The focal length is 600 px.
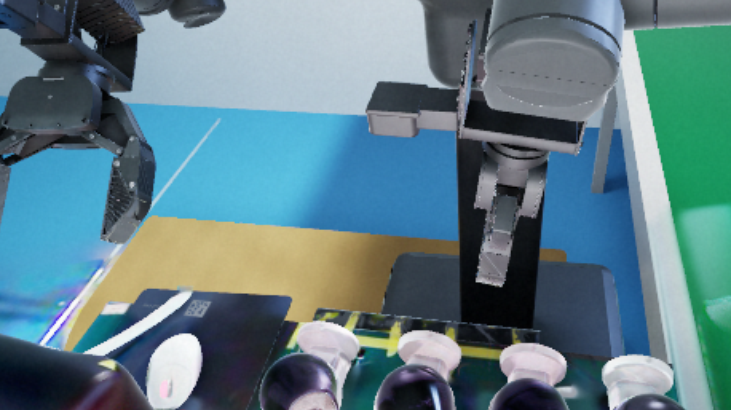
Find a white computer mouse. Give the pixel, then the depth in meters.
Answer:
(165,382), 0.764 meters

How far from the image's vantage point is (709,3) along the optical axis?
0.938ft

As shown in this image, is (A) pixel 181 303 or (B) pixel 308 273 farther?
(B) pixel 308 273

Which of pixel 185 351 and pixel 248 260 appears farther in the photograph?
pixel 248 260

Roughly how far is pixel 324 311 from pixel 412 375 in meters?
0.259

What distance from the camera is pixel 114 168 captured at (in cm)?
52.2

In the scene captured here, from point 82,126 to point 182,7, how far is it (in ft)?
1.211

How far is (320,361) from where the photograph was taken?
0.666m

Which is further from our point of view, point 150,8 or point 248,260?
point 248,260

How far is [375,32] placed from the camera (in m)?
2.384

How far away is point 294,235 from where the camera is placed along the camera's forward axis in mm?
2096

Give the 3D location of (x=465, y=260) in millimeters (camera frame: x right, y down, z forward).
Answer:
(190, 105, 1107)

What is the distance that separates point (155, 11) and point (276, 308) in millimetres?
427

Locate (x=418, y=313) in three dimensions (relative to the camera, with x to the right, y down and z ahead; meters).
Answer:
(0.132, 0.258, 1.427)

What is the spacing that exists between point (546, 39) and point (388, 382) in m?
0.440

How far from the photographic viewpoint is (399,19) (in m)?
2.320

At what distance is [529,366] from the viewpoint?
684mm

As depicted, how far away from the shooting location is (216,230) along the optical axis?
2167mm
